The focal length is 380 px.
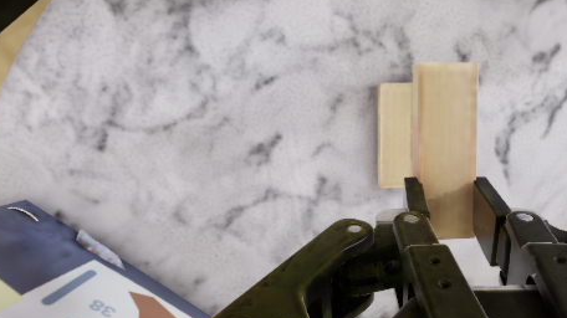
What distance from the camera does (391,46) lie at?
26.1 cm

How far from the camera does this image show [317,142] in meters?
0.276

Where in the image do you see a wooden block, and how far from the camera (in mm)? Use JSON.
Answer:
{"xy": [456, 118], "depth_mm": 142}

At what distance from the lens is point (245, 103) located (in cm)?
28.0

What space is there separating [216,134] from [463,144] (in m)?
0.183

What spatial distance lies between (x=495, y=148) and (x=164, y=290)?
26.2cm

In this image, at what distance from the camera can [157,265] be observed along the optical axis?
0.303 m

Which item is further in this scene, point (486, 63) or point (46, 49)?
point (46, 49)

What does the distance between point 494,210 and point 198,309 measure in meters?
0.239

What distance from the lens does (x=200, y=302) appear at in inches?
11.91

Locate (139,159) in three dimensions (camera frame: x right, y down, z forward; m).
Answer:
(-0.089, 0.000, 0.294)

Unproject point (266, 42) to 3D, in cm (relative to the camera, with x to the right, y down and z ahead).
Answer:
(-0.5, -8.1, 27.3)

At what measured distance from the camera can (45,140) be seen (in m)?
0.301

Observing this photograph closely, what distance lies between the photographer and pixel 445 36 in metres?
0.254

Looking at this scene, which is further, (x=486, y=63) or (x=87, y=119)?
(x=87, y=119)

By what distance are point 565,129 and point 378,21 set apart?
0.550ft

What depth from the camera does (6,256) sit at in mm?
254
